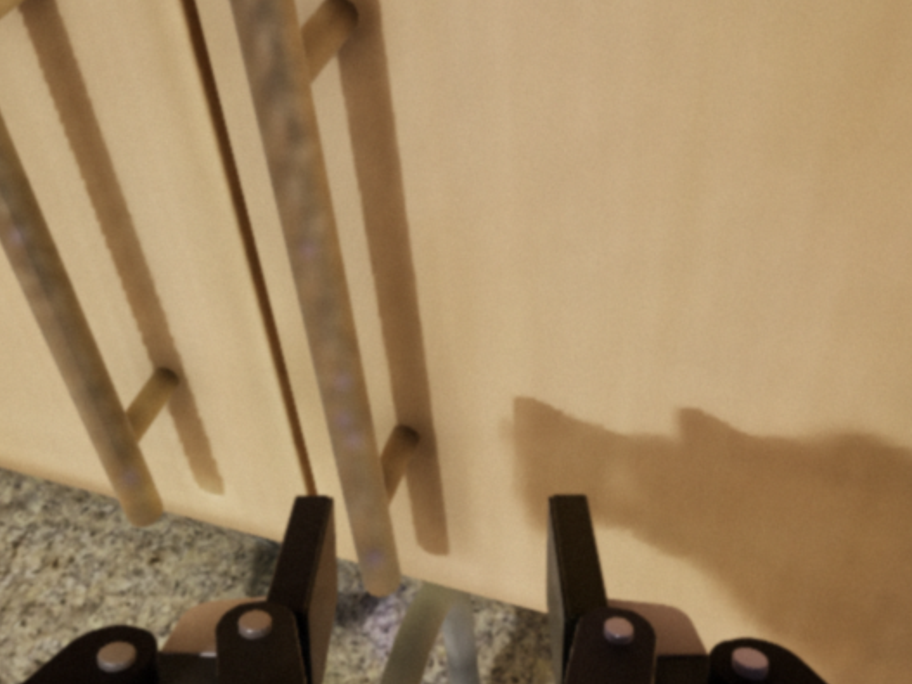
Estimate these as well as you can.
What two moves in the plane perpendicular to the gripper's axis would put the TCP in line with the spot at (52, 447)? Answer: Left 6.0 inches / down 2.8 inches
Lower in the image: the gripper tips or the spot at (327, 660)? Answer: The spot at (327, 660)
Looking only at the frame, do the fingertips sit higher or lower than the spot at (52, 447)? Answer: Lower
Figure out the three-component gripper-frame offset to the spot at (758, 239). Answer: Right 2.7 inches / up 1.8 inches / forward 1.9 inches
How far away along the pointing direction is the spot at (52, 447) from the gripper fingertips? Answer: 7.6 inches
